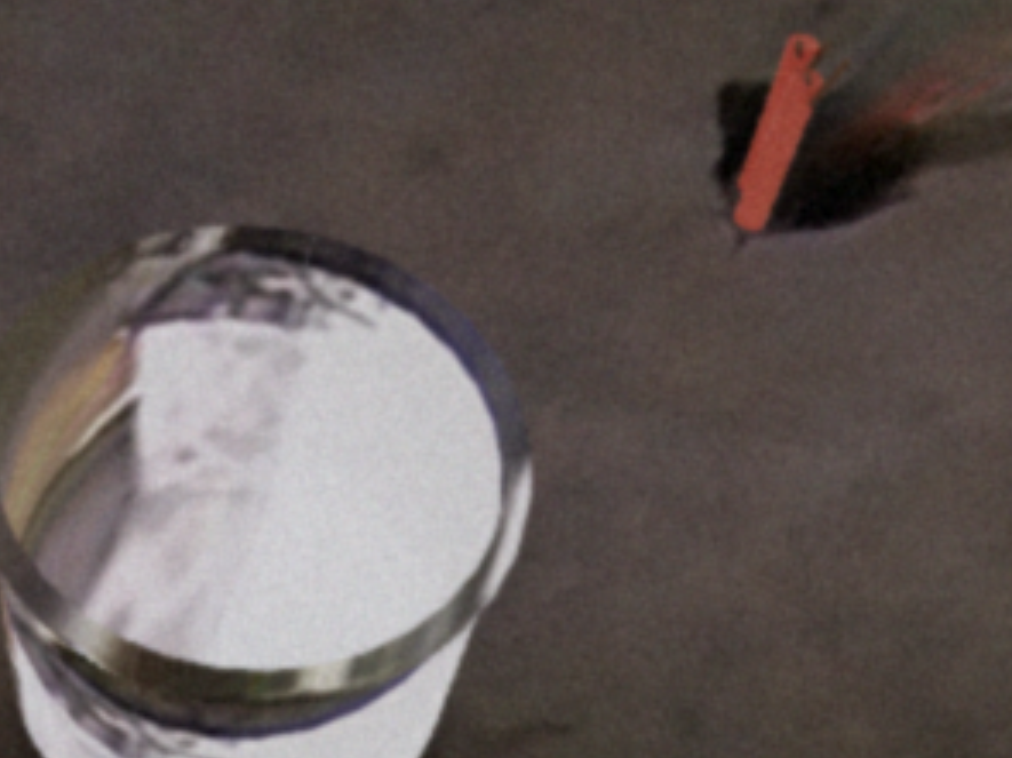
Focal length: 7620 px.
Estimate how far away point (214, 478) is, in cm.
447.3
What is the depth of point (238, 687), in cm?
415.5
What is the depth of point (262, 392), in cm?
441.3
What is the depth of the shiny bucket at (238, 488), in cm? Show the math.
Physical span ≈ 30.5 cm
Opposite edges: (0, 592), (531, 468)
Apparent span = sqrt((531 - 0)^2 + (592 - 468)^2) = 545 px
Distance = focal length * physical span / apparent span = 7620 * 30.5 / 545 = 426.4 cm
